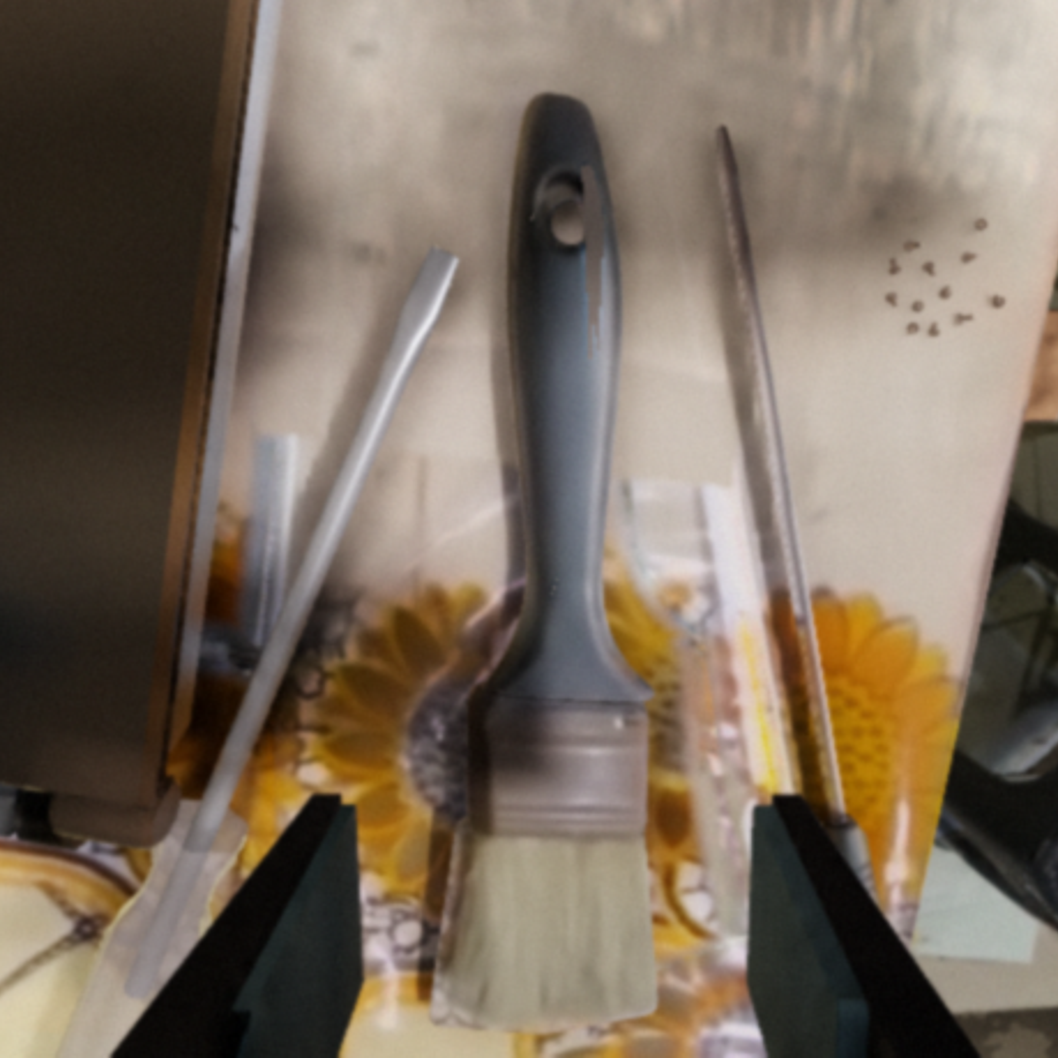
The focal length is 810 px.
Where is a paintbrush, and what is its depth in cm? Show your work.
Position in the image: (517, 948)
Edges: (540, 1034), (618, 244)
Span in the image = sqrt((618 - 540)**2 + (1034 - 244)**2) = 794 px
Physical span ~ 17.7 cm
Depth = focal length * physical span / span in the image = 810 * 17.7 / 794 = 18.1 cm
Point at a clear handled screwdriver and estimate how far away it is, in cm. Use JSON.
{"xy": [174, 927], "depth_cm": 17.5}
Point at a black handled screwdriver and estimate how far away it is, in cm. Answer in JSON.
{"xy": [851, 849], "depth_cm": 18.0}
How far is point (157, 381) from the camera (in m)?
0.143
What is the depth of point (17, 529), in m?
0.148
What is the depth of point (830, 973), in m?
0.082
